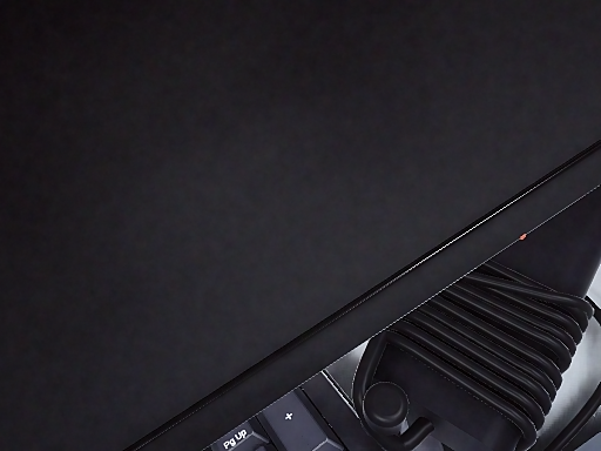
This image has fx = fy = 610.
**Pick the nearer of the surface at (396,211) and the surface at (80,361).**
the surface at (80,361)

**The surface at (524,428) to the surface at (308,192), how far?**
113 millimeters

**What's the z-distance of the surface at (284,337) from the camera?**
144 millimeters

